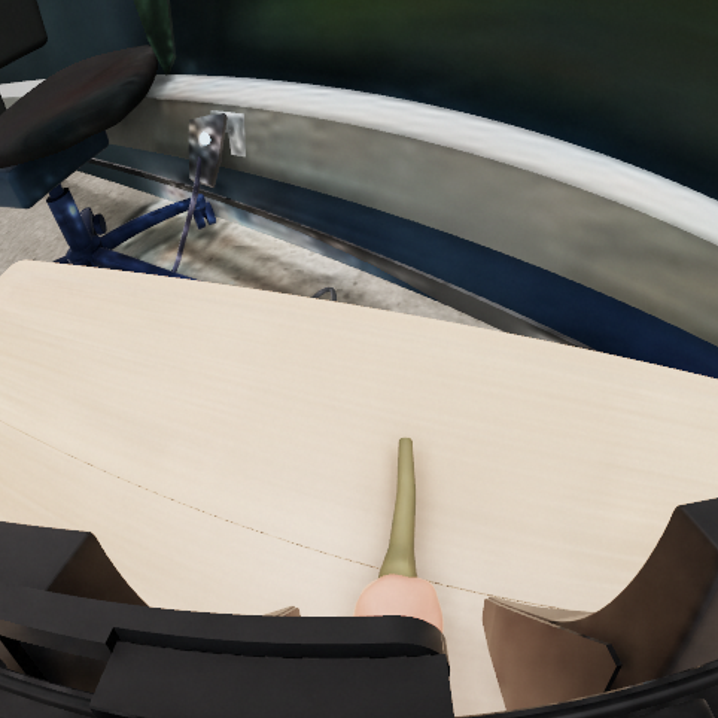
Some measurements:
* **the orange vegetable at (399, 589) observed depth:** 0.153 meters.
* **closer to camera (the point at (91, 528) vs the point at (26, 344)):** The point at (91, 528).
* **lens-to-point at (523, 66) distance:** 0.533 meters.
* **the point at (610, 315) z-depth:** 0.708 meters.
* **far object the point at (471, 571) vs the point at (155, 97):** The point at (155, 97).
